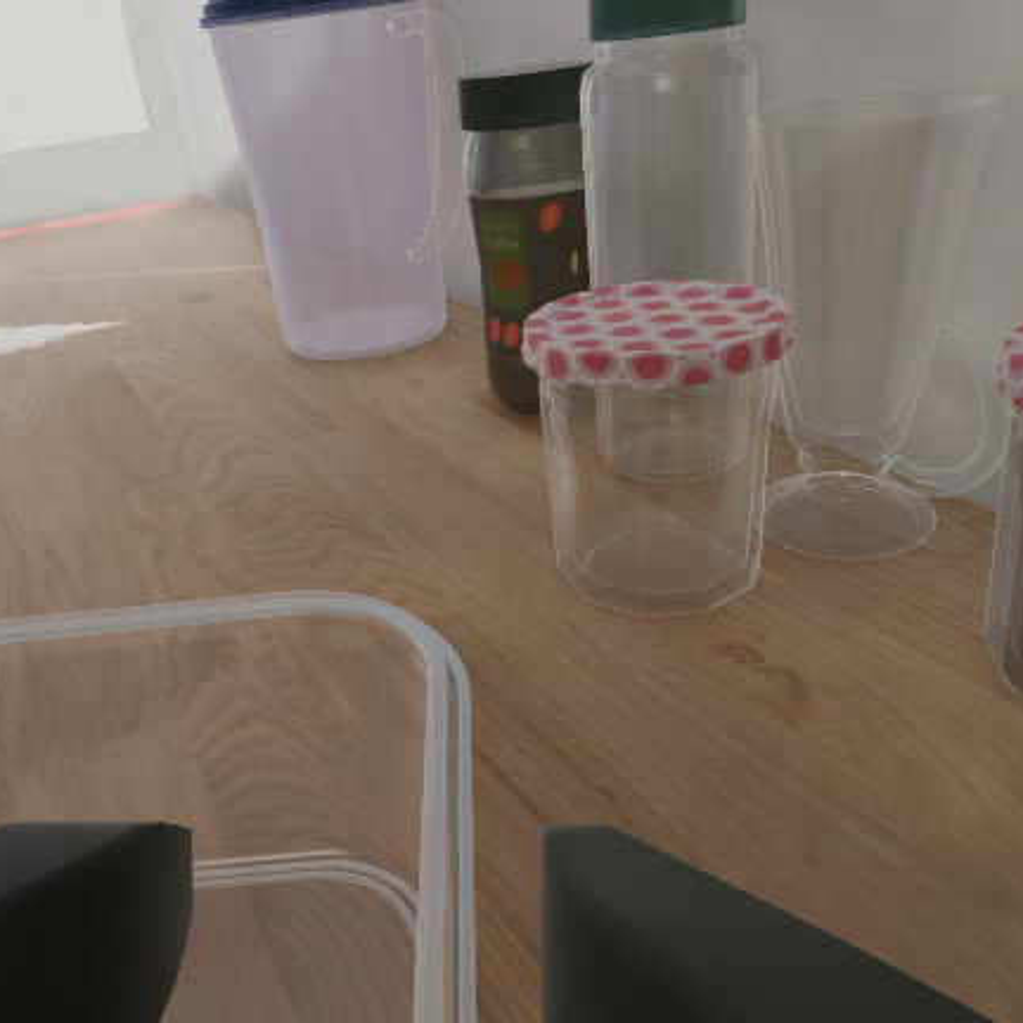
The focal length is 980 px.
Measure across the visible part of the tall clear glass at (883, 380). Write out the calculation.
True size ≈ 16.1 cm
Edge pixels: (874, 94), (890, 556)
Size in pixels = √((890 − 874)² + (556 − 94)²) = 462 px
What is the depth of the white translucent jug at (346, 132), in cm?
55.3
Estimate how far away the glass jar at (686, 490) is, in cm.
32.1
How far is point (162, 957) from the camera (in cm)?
8.7
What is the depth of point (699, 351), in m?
0.28
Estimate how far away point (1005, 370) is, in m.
0.25
